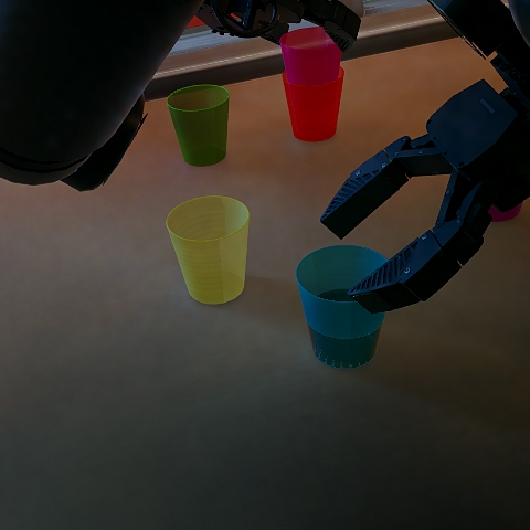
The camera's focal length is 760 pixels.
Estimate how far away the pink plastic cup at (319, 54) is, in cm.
89.3
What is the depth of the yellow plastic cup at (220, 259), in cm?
71.7
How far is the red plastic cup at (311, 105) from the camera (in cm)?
93.9
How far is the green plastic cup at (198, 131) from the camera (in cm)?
97.6
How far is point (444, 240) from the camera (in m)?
0.51
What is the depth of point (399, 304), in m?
0.54
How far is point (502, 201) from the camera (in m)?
0.53
